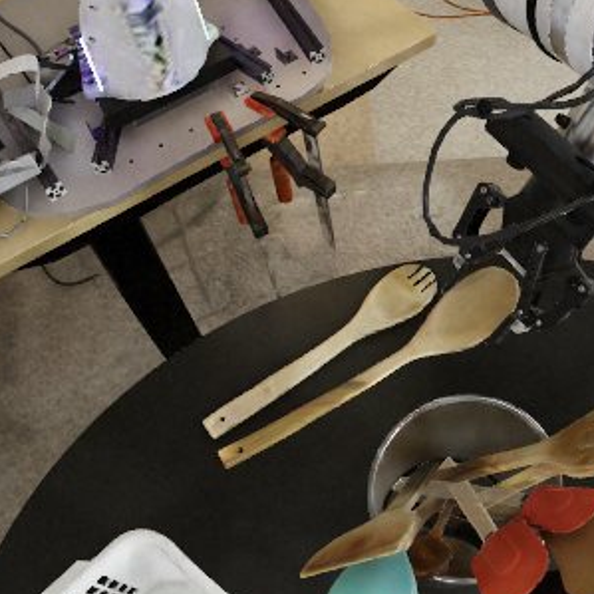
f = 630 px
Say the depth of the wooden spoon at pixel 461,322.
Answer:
That's 21.8 in.
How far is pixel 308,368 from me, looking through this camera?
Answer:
The camera is 26.1 in from pixel 308,368.
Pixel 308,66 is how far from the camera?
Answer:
It's about 29.0 in away.
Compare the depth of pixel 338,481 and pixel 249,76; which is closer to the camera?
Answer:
Looks like pixel 338,481.
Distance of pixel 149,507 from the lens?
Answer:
Looks like 24.1 in.
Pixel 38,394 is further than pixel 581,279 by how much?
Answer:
Approximately 41.5 in.
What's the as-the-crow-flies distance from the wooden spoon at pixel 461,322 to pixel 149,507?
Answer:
14.0 in or so.
